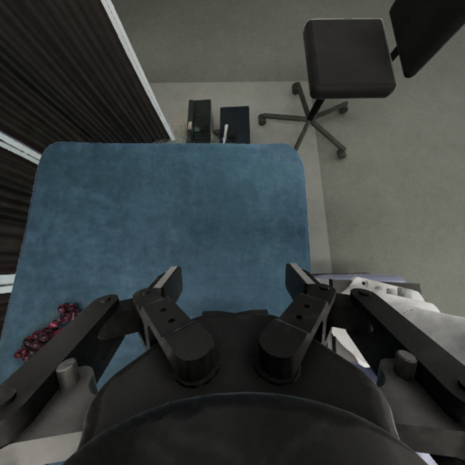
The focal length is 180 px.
[request] how far ahead along the gripper direction is the spot at (245, 216)
Answer in a sentence.
[reply] The axial distance from the jaws to the spot at (245, 216) is 12.1 inches.
[request] Give the two-axis move, ignoring depth, that centers the gripper on the spot at (109, 213). Answer in a sentence.
[reply] To aim the arm at the spot at (109, 213), jog it 12.3 inches to the left and 0.9 inches up.
[request] Next target the spot at (441, 315): what gripper-frame move gets the fingertips there? Answer in a sentence.
[reply] To land the fingertips on the spot at (441, 315), translate the gripper 11.0 inches to the right, 3.6 inches down and 2.6 inches forward.
[request] Gripper-to-spot at (245, 216) alignment offset, please. Answer in a sentence.
[reply] Along its own axes, the gripper should go toward the spot at (245, 216) by 1.3 inches to the right and 0.6 inches up.
[request] If the hand keeps moving straight where it points, how far until the fingertips are level with the spot at (109, 213)? Answer in a sentence.
[reply] In the gripper's forward direction, the gap from the tips to the spot at (109, 213) measures 12.2 inches.
